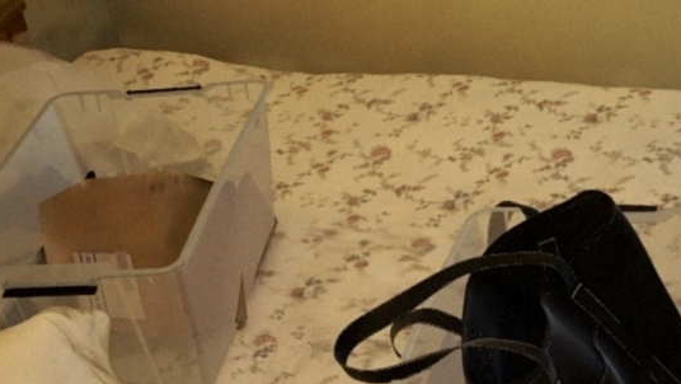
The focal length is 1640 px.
- The black bag at column 610, row 357 — depth (m)? Digits only.
= 2.0
- Pixel column 483, row 60 — depth (m)? Digits only.
= 3.4
- Pixel column 571, row 173 — depth (m)? Digits only.
= 2.8
- Pixel column 548, row 345 — depth (m)? Digits only.
= 1.9
- Pixel column 47, row 59 — depth (m)? Digits only.
= 3.1
- Pixel column 640, row 365 — depth (m)? Digits only.
= 2.1
